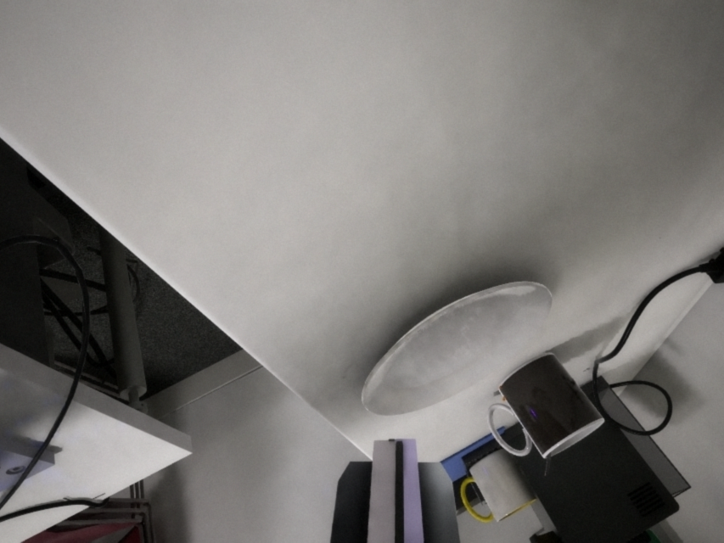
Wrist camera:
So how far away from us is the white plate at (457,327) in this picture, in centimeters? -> 38.4
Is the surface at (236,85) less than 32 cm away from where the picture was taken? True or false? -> True.
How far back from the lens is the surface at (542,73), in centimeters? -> 21.5
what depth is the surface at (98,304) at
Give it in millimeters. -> 1419
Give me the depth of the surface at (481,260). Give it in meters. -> 0.325
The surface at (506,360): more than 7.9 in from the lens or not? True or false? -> True.
